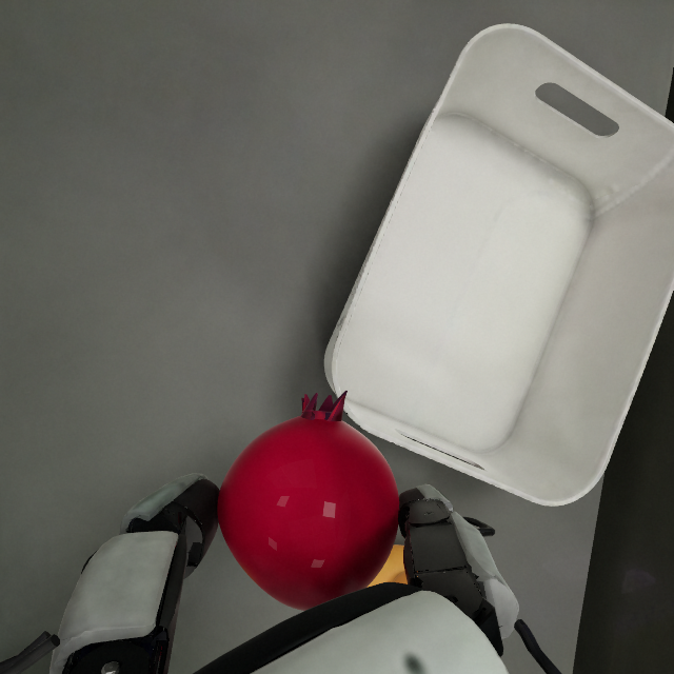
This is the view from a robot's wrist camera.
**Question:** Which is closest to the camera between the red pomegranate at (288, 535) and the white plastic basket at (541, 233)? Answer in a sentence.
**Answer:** Between the red pomegranate at (288, 535) and the white plastic basket at (541, 233), the one more in the foreground is the red pomegranate.

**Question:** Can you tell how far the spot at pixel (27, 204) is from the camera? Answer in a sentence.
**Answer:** The photo places the spot at pixel (27, 204) at a depth of 30.9 cm.

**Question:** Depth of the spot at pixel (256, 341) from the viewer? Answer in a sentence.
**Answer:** The z-distance from the camera to the spot at pixel (256, 341) is 34.2 cm.

